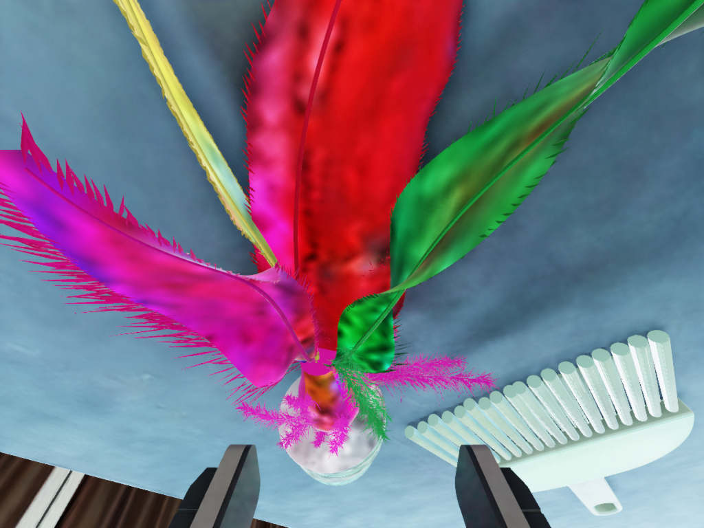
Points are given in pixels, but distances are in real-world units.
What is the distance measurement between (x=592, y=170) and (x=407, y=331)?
3.01 inches

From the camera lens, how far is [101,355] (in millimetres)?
116

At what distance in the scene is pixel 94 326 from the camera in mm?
107

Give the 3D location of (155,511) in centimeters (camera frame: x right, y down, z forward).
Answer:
(-32.7, 41.3, 47.1)

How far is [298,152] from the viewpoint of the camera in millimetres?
54

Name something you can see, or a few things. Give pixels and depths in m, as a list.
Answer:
- colourful feathery ornament (347, 219): 0.065 m
- pale green hand brush (590, 455): 0.153 m

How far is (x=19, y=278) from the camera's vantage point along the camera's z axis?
0.094 metres

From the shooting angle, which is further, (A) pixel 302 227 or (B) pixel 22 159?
(A) pixel 302 227

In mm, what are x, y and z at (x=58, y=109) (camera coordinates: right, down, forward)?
(-70, -37, 67)

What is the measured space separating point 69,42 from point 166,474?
0.229 metres

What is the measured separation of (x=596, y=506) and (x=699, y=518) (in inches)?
5.74

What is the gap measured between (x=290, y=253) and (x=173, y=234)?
0.145ft

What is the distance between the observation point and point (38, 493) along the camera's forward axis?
405mm

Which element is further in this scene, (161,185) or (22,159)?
(161,185)

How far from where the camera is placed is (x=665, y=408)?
0.451 feet

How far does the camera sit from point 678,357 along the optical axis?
124 millimetres

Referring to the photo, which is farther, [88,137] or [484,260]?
[484,260]

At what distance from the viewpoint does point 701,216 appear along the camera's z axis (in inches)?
3.36
